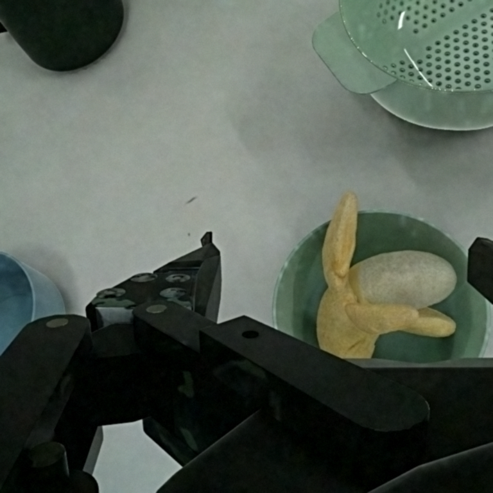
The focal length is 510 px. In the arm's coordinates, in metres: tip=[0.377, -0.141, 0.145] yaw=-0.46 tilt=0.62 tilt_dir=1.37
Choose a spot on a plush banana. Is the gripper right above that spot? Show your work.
Plush banana: pixel (371, 298)
Where the gripper would land: (351, 310)
Gap right in the picture ≈ 0.011 m
Gap up in the picture ≈ 0.009 m
Picture right, in the arm's axes = (cos(yaw), sin(yaw)) = (cos(-0.46), sin(-0.46)) = (0.896, -0.444)
Picture up, in the arm's axes = (-sin(yaw), cos(yaw)) = (0.444, 0.896)
Move = gap right × picture right + gap up × picture up = 0.011 × (0.896, -0.444) + 0.009 × (0.444, 0.896) = (0.014, 0.003) m
Goal = tip + move = (0.377, -0.141) + (0.014, 0.003) = (0.391, -0.138) m
Distance to move = √(0.014² + 0.003²) = 0.014 m
Lined up (within 0.02 m)? 0.014 < 0.02, so yes
